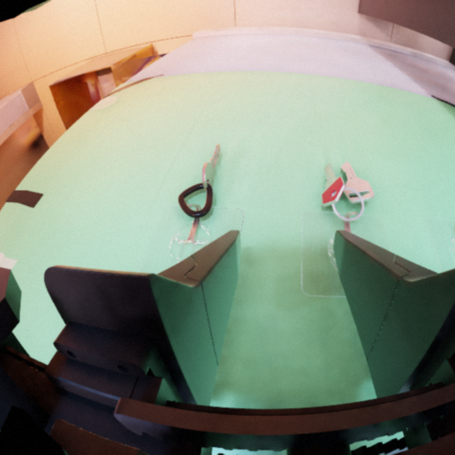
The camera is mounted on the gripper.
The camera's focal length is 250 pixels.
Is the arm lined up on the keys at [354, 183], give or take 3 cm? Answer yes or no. No.
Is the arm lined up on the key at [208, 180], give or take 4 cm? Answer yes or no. No.
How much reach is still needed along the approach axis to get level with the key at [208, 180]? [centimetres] 6.6 cm.
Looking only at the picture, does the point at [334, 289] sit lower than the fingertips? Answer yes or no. Yes.
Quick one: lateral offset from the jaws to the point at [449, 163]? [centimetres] Right by 18.1 cm.
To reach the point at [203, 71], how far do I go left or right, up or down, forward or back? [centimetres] Left by 11.9 cm, then up by 14.2 cm, then forward by 35.7 cm.
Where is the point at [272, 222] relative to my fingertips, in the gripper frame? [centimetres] Left by 0.5 cm, then down by 1.0 cm, then forward by 4.4 cm.
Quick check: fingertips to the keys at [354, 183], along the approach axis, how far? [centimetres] 6.3 cm.
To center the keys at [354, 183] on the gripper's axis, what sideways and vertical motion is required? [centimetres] Right by 5.1 cm, then up by 1.1 cm.
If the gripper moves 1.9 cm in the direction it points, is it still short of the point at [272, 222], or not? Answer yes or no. Yes.
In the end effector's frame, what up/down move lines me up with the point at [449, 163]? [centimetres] Up by 2.6 cm.
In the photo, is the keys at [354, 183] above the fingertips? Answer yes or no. Yes.
